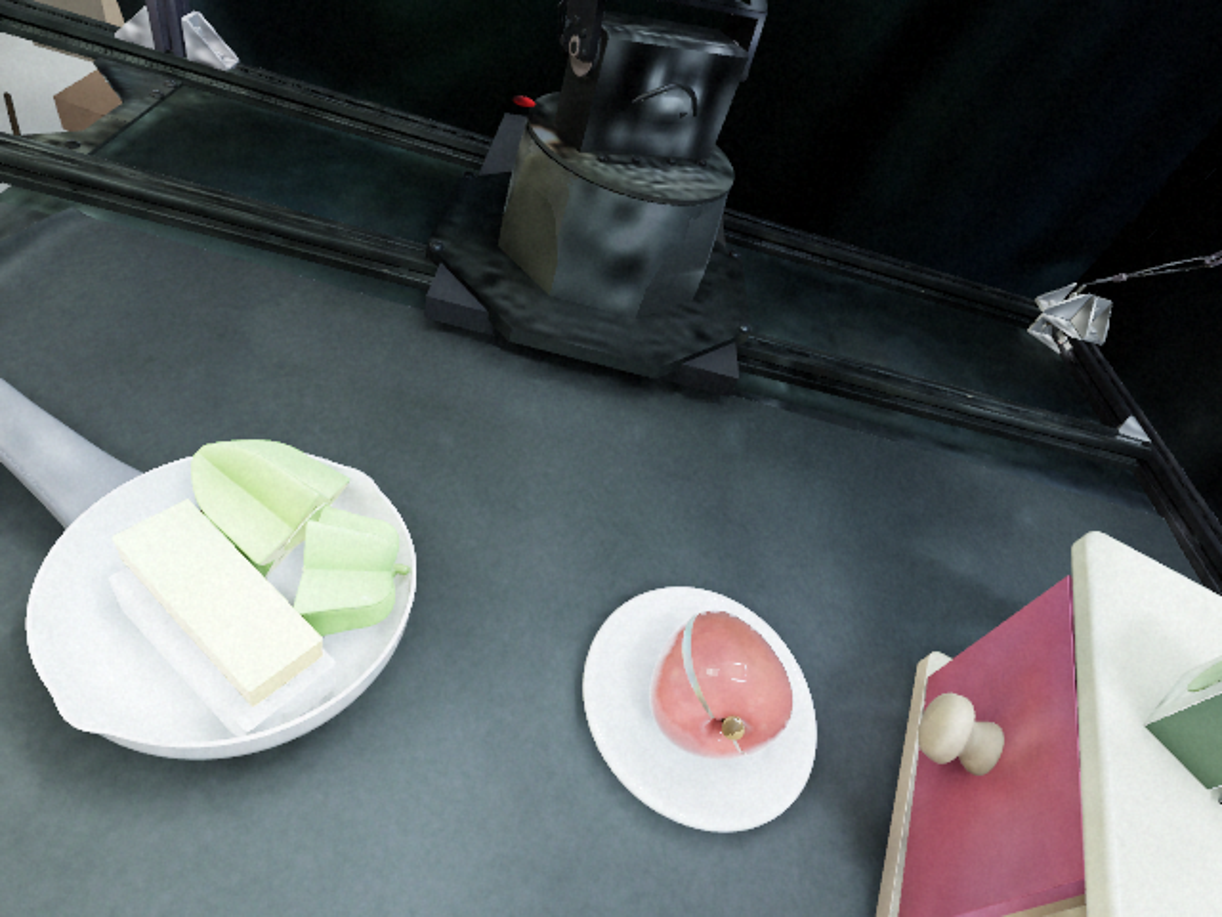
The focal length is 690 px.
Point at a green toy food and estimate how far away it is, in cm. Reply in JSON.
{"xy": [340, 602], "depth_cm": 23.7}
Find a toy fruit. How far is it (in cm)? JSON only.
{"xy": [667, 696], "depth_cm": 24.9}
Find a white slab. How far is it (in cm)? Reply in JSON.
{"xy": [228, 707], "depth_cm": 21.6}
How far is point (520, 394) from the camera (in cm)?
38.3
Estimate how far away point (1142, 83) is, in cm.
48.3
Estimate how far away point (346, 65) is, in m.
0.508
